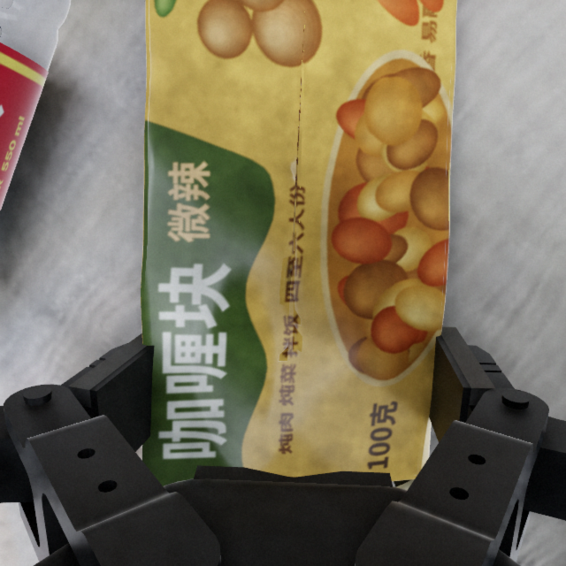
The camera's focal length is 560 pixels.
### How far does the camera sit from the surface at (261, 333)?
13.4 cm.

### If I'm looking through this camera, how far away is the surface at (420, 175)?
Estimated at 13.5 cm.

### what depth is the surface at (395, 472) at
Maybe 14.3 cm.

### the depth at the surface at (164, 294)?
13.2 cm, roughly.

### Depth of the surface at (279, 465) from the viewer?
That's 13.9 cm.

